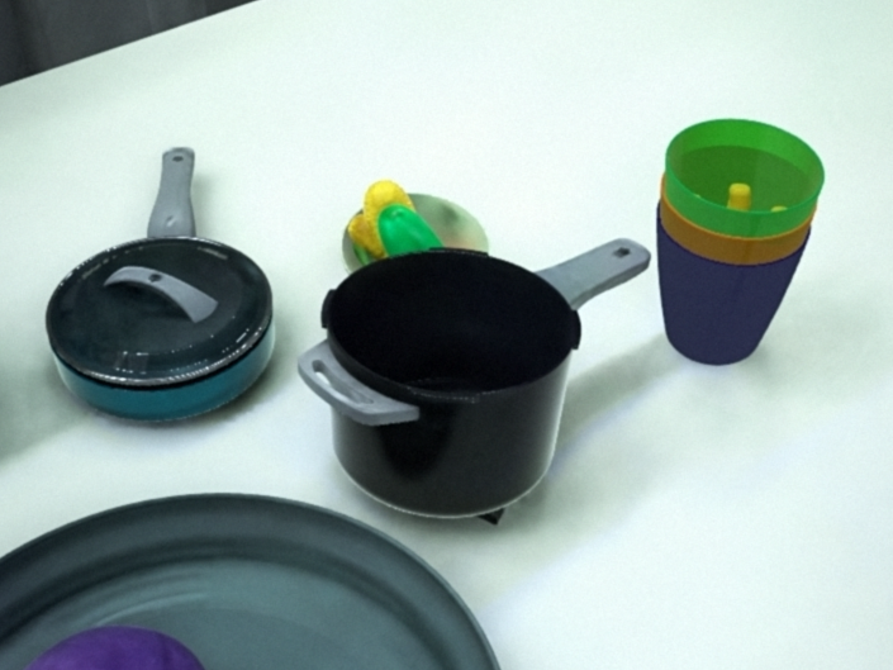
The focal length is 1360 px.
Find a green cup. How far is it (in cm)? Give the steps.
Pixel: (718, 151)
Opposite edges: (665, 177), (824, 177)
Apparent size = 824 - 665 = 159 px
Physical size ≈ 7.9 cm
Distance from the camera = focal length · physical size / apparent size = 1360 · 7.9 / 159 = 67.6 cm
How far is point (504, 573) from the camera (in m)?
0.622
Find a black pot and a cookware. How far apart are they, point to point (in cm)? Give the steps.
Black pot: pixel (475, 398), depth ≈ 57.1 cm
Cookware: pixel (165, 298), depth ≈ 68.9 cm
Difference in the image plane ≈ 16.8 cm
Depth difference = 68.9 - 57.1 = 11.8 cm
Distance = √(difference in the image plane² + depth difference²) = √(16.8² + 11.8²) = 20.5 cm
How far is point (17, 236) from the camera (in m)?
0.782
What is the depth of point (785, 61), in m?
0.953
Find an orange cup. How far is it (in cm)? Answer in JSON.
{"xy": [766, 248], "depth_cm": 65.3}
